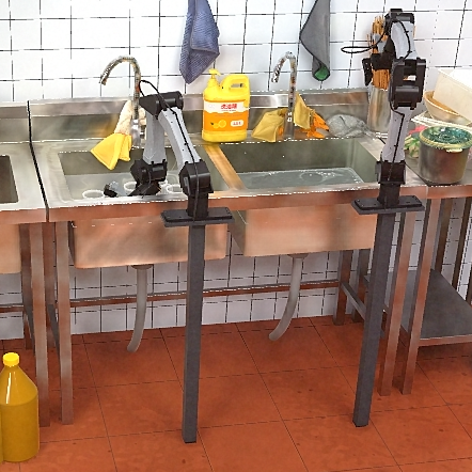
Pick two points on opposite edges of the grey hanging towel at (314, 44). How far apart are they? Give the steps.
True span ≈ 26.0 cm
Endpoints: (314, 3), (314, 77)
Span in the image = 77 - 3 = 74 px
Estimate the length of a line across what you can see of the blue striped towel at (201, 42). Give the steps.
True span ≈ 12.3 cm
Endpoints: (182, 39), (218, 45)
Span in the image = √((218 - 182)² + (45 - 39)²) = 36 px
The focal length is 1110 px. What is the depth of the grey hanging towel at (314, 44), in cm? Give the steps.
Distance from the camera = focal length · true span / span in the image = 1110 · 26.0 / 74 = 390.0 cm
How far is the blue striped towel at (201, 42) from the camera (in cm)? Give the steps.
Distance from the camera = focal length · true span / span in the image = 1110 · 12.3 / 36 = 379.2 cm
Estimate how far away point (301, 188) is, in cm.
352.4
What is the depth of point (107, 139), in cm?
376.6
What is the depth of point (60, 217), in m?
3.354
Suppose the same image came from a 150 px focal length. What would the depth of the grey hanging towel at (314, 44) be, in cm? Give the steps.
Distance from the camera = focal length · true span / span in the image = 150 · 26.0 / 74 = 52.7 cm
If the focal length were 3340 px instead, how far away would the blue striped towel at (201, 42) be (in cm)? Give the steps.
Distance from the camera = focal length · true span / span in the image = 3340 · 12.3 / 36 = 1141.2 cm
